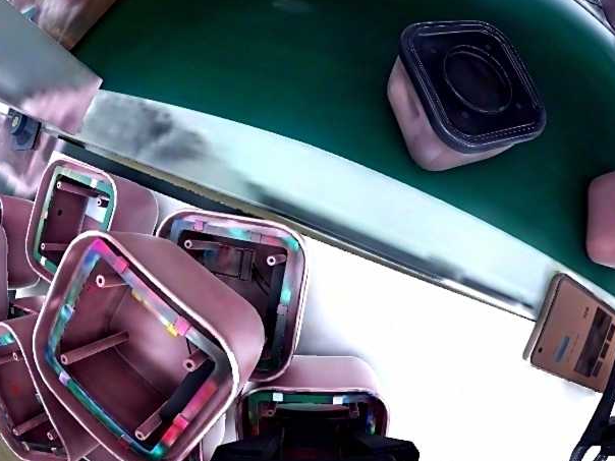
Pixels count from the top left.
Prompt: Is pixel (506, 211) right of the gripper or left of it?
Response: The answer is right.

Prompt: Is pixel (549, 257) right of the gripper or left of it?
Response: The answer is right.

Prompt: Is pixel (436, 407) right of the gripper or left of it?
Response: The answer is right.

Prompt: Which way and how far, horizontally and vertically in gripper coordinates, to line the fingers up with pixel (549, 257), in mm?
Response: The gripper should go 200 mm to the right and 107 mm up.

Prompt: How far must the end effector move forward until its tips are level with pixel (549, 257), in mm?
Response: Something like 16 mm.

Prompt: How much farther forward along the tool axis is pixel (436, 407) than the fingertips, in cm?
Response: 2.6 cm along the approach axis.

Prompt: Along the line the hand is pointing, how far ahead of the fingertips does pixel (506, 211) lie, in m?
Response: About 0.021 m, forward only.

